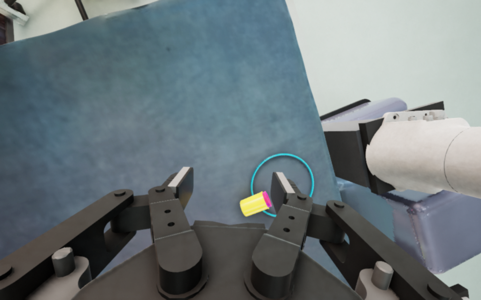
Q: Teleop check — nudging the hand 10 centimeters forward, would it still be short of the teal ring at pixel (x=283, y=154)? Reply YES or NO.
A: YES
Q: Before grasping the yellow cup at pixel (x=258, y=204), should you move the gripper right? Reply YES or NO.
A: YES
Q: Operator question: is the teal ring at pixel (x=283, y=154) to the gripper's left in this view? Reply YES or NO.
A: NO
Q: Side of pixel (x=430, y=179) with respect to the end effector: left or right? Tell me briefly.
A: I'm going with right.
